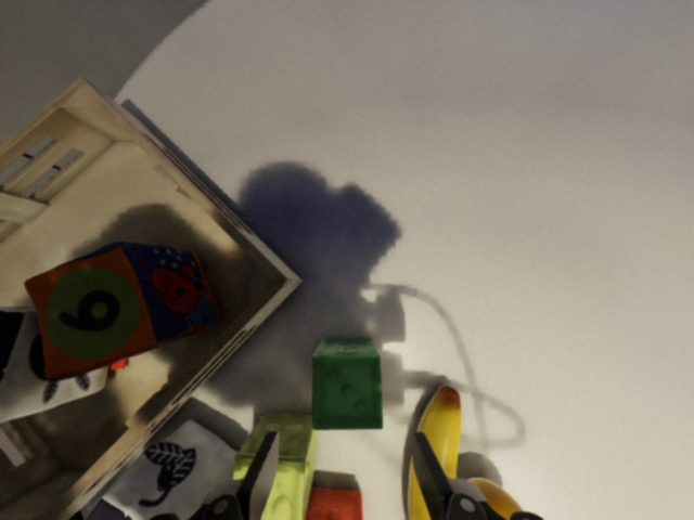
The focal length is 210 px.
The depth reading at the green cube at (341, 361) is 16.4 cm.
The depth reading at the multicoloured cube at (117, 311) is 14.1 cm.
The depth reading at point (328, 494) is 19.5 cm.
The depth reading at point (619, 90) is 24.3 cm.
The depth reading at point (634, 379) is 20.7 cm.
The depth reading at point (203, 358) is 16.5 cm.
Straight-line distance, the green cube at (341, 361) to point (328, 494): 14.4 cm.
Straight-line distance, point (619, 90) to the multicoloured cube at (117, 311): 54.2 cm.
